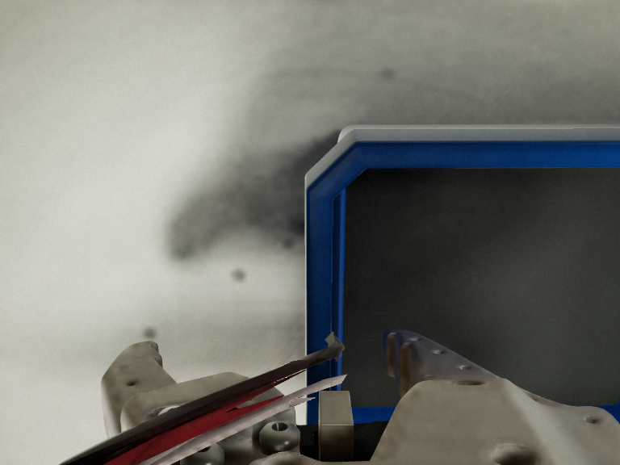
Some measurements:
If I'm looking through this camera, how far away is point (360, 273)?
About 7.8 inches.
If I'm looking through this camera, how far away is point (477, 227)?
About 7.6 inches.
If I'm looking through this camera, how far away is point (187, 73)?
About 7.0 inches.
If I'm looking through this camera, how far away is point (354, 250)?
About 7.7 inches.
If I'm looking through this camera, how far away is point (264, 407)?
About 2.8 inches.
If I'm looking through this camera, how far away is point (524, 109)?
About 7.2 inches.
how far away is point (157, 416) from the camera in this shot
About 2.4 inches.
